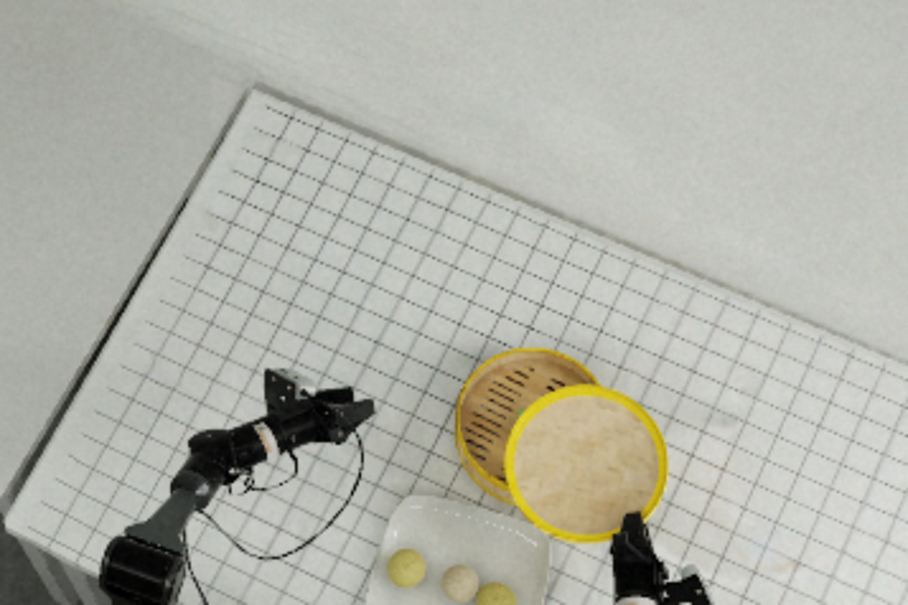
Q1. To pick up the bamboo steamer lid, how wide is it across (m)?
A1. 0.22

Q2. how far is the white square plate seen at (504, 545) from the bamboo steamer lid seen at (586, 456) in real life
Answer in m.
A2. 0.18

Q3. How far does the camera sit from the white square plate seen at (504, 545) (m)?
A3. 3.29

